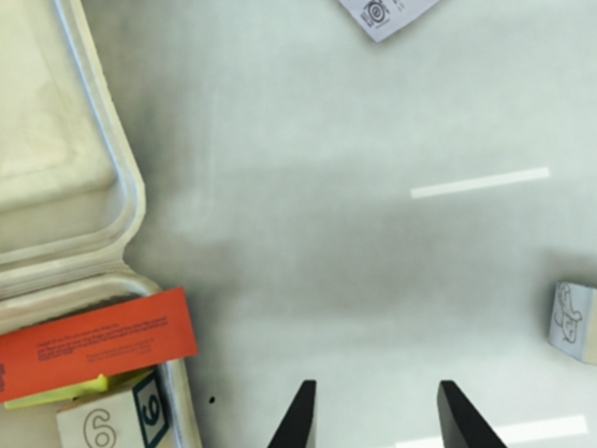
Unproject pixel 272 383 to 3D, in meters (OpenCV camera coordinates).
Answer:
(-0.012, 0.078, 0.191)

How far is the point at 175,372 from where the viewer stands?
0.552 ft

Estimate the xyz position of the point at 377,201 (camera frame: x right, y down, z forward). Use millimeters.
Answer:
(40, -11, 186)

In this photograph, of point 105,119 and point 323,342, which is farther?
point 323,342

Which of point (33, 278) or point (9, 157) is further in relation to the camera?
point (9, 157)

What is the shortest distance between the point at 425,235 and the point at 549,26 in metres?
0.12

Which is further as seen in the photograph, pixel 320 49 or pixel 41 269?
pixel 320 49

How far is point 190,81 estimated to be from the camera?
20.6 centimetres

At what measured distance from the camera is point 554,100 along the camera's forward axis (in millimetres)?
172

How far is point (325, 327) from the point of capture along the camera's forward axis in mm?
188

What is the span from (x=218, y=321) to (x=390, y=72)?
153 millimetres

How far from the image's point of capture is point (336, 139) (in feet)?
0.63

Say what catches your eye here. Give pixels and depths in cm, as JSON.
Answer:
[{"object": "small cube", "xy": [104, 434], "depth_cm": 16.8}]

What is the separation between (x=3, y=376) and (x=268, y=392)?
0.11 metres

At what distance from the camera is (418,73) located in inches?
7.27

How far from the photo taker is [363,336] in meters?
0.18

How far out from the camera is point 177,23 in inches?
8.22

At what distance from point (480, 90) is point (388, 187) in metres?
0.07
